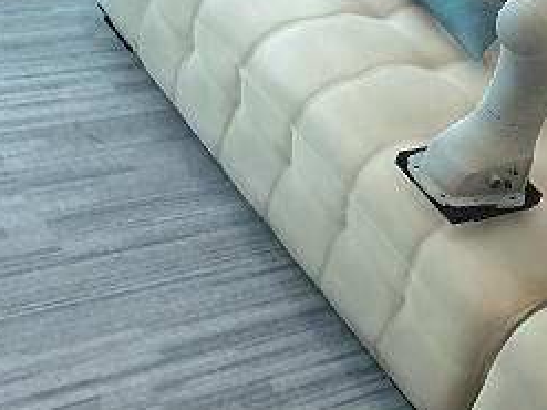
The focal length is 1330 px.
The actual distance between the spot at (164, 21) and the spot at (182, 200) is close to 0.41 m.
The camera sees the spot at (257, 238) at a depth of 2.72 m.
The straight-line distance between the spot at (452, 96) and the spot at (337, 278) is 0.42 m.
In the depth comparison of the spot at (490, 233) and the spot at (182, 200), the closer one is the spot at (490, 233).
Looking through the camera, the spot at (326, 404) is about 2.41 m away.
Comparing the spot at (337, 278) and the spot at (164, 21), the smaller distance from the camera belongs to the spot at (337, 278).
